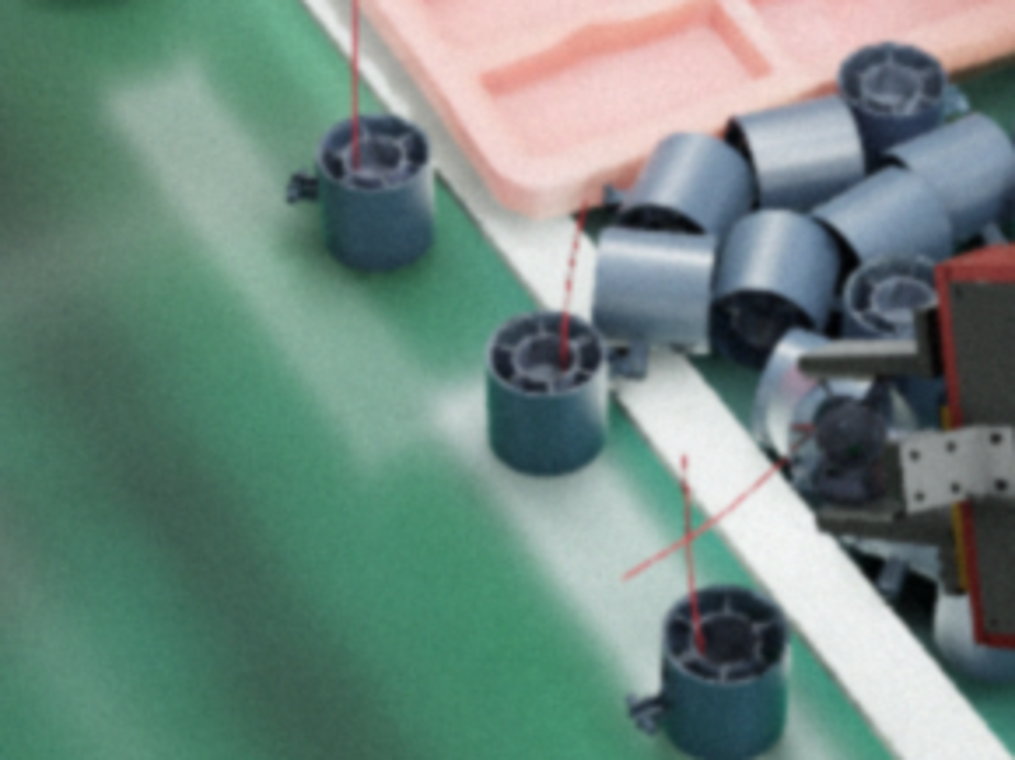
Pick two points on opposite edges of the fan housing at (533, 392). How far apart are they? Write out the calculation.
Physical size ≈ 5.2 cm
Opposite edges: (487, 392), (605, 392)
Apparent size = 605 − 487 = 118 px
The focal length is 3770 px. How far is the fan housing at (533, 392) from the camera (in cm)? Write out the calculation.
Distance = focal length × physical size ÷ apparent size = 3770 × 5.2 ÷ 118 = 166.1 cm
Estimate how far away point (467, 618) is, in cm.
161.9
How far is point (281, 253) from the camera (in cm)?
177.5
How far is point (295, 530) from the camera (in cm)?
165.1
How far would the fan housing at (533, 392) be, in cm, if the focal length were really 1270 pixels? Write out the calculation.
Distance = focal length × physical size ÷ apparent size = 1270 × 5.2 ÷ 118 = 56.0 cm
